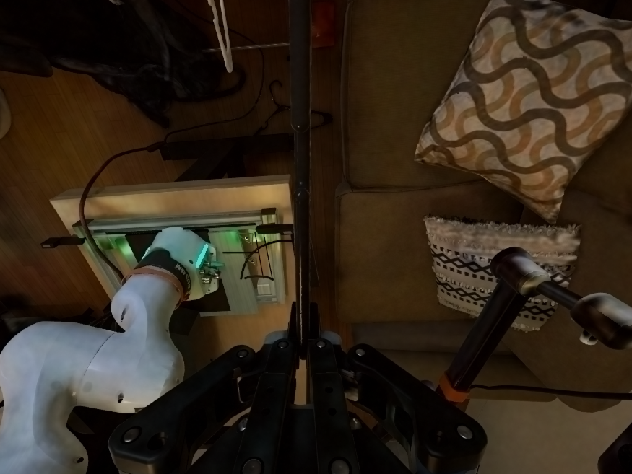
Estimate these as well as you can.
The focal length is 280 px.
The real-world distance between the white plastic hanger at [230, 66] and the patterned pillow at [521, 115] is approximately 701 mm.
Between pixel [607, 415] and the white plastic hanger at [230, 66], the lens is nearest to the white plastic hanger at [230, 66].
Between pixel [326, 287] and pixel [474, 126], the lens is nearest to pixel [474, 126].
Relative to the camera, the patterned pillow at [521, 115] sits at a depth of 684 mm.
